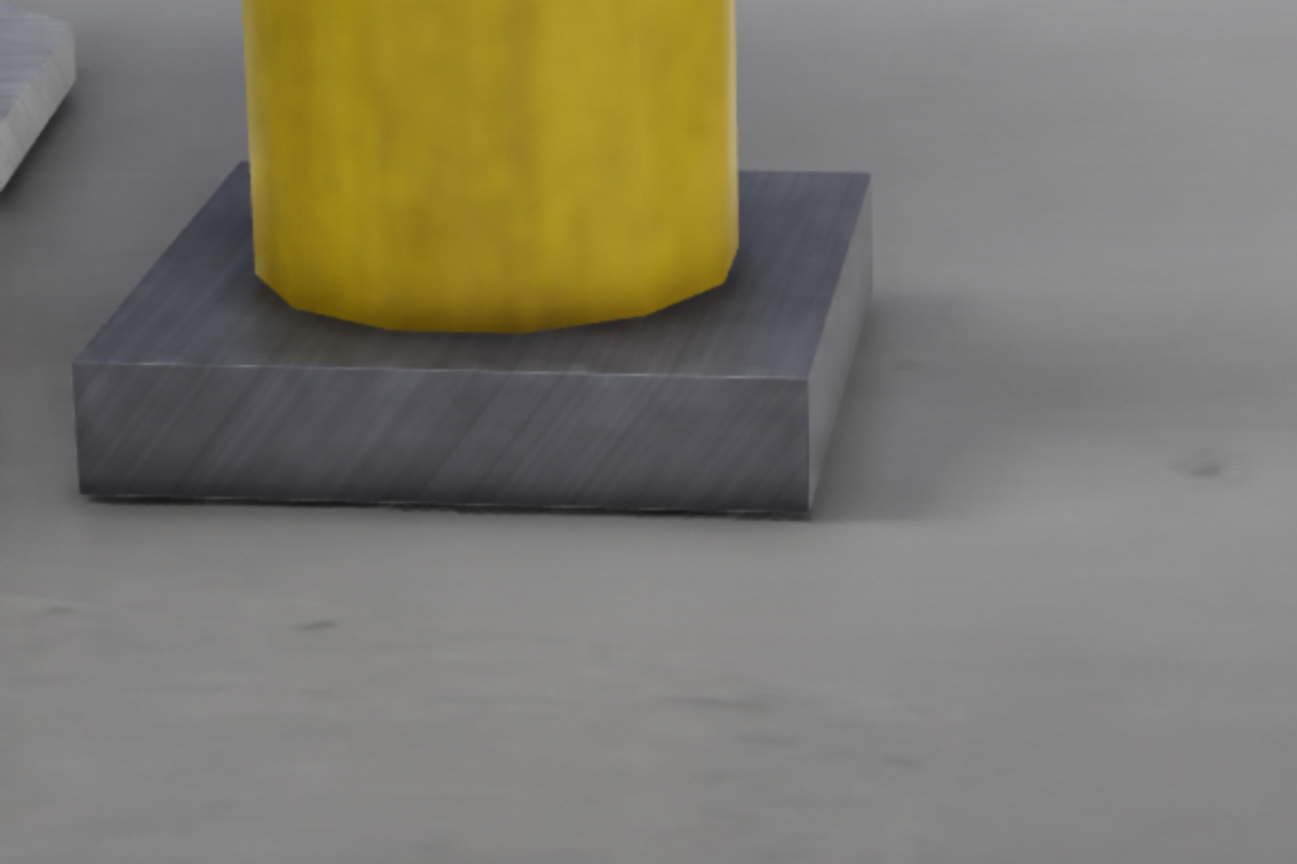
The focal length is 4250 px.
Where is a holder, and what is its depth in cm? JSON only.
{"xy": [497, 220], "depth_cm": 35.8}
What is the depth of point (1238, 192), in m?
0.446
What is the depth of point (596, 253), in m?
0.362
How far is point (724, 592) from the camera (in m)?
0.337
